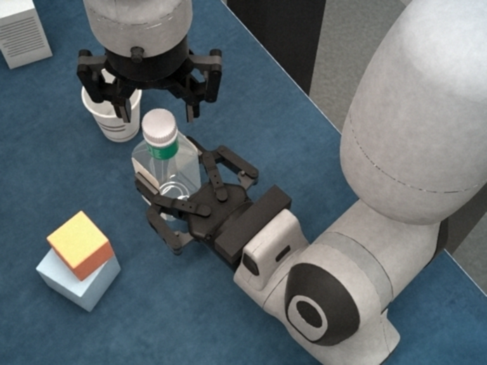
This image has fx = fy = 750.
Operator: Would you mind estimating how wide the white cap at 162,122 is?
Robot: Something like 4 cm.
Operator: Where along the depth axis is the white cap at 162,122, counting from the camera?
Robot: I'd estimate 79 cm.
